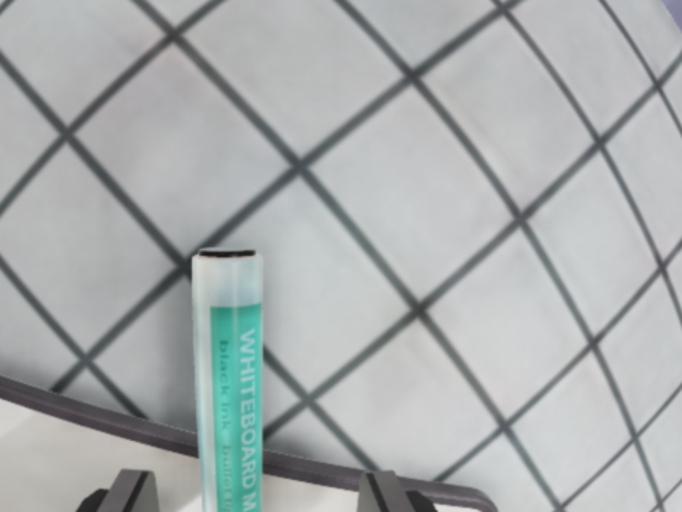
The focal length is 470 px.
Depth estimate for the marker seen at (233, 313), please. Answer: 3.6 inches.
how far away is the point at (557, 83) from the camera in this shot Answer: 4.8 inches.
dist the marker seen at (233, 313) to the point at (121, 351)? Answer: 1.6 inches.
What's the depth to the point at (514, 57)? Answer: 4.7 inches.
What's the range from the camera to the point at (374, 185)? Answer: 4.5 inches.
